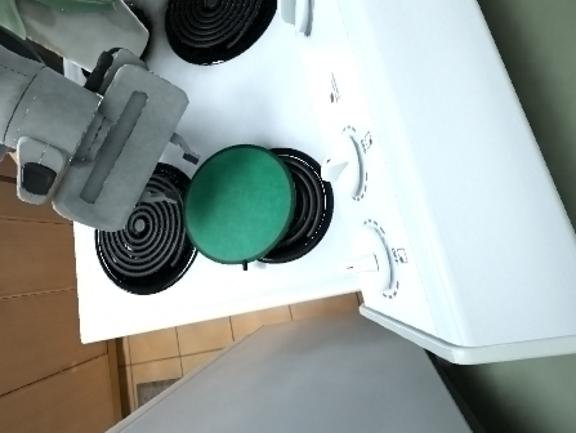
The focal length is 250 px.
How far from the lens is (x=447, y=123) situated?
0.12 m

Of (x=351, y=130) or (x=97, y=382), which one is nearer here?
(x=351, y=130)

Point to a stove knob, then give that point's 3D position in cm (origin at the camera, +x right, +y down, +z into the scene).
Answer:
[290, 7], at (0.5, -18.7, 22.4)

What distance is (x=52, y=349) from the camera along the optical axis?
1.25 meters

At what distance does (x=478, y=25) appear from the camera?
0.385 ft

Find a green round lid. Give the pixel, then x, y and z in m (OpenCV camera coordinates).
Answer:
(255, 213), at (-0.044, -0.006, 0.386)

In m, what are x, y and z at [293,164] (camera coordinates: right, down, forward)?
(0.013, -0.084, 0.397)

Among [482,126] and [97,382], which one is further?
[97,382]

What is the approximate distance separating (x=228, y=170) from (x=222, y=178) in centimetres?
1.6

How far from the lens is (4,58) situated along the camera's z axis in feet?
0.76

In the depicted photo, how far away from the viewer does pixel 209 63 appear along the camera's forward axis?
481 millimetres

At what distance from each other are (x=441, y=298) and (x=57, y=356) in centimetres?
175.2

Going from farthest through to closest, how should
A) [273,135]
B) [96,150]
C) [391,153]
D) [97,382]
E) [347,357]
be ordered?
[97,382] → [347,357] → [273,135] → [96,150] → [391,153]

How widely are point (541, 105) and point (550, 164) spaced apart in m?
0.05

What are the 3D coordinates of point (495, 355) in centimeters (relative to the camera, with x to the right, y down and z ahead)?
(8.9, 5.8, 10.0)

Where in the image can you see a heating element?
[141,227]

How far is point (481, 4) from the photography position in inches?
9.49

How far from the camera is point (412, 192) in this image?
12.1 cm

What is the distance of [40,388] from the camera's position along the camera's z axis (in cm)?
118.1

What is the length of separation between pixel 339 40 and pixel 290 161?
0.23 m
